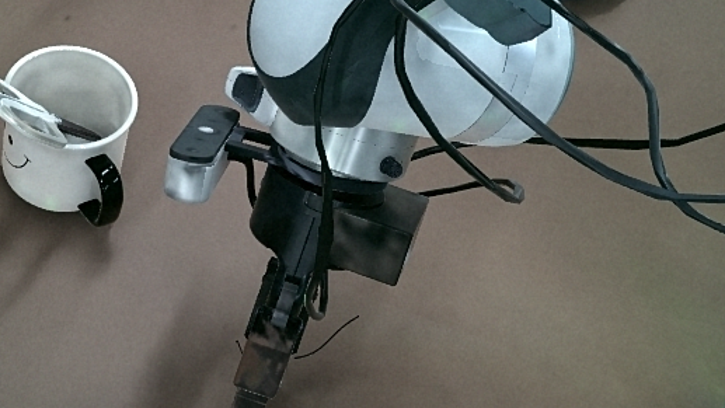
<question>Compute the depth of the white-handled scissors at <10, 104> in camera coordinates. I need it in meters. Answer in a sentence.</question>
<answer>The camera is 0.978 meters from the white-handled scissors at <10, 104>.</answer>
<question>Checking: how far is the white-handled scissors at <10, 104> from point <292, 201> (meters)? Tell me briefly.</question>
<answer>Roughly 0.219 meters.</answer>
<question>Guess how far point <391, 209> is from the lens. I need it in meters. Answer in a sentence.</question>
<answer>It's about 0.912 meters away.</answer>
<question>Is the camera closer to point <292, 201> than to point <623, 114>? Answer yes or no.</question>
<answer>yes</answer>
